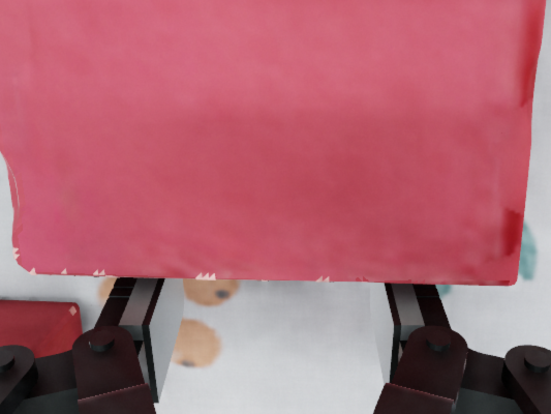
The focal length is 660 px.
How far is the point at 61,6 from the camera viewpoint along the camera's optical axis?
13.3 cm

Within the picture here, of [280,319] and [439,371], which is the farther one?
[280,319]

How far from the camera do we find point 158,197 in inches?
5.67

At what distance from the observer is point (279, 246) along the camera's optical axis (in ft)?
0.47

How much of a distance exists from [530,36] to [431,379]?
68 millimetres

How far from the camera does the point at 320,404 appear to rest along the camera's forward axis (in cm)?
21.3

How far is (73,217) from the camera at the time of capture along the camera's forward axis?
148 mm

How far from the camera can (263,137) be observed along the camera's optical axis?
0.450 ft

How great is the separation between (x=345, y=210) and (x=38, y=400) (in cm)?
7.2

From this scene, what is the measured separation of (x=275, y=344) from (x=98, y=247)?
0.258 ft

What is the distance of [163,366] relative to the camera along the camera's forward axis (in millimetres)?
157

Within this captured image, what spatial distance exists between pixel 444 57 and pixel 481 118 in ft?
0.05

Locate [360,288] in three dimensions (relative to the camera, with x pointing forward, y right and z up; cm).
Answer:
(19.9, 2.6, -2.5)

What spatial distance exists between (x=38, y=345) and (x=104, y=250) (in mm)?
54

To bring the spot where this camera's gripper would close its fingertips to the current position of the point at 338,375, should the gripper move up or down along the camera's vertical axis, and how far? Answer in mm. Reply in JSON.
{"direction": "down", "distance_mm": 34}

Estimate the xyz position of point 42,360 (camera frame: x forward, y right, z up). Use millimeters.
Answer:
(139, -48, -32)

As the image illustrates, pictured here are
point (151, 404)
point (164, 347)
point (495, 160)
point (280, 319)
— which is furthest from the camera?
point (280, 319)

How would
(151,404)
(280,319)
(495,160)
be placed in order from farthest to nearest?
(280,319) > (495,160) > (151,404)

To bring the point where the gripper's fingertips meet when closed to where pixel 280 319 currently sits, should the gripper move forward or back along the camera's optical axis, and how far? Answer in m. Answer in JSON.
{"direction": "forward", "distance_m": 0.030}

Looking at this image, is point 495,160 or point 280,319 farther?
point 280,319

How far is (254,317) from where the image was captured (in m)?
0.21

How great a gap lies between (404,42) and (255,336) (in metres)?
0.11

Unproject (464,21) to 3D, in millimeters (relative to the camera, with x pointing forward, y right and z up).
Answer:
(125, 36, 36)

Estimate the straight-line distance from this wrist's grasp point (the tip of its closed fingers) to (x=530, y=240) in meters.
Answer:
0.07

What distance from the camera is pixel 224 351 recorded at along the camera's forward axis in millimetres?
212

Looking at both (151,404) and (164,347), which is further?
(164,347)

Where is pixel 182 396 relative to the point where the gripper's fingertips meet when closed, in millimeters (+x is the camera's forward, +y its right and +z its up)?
(44, -31, -43)
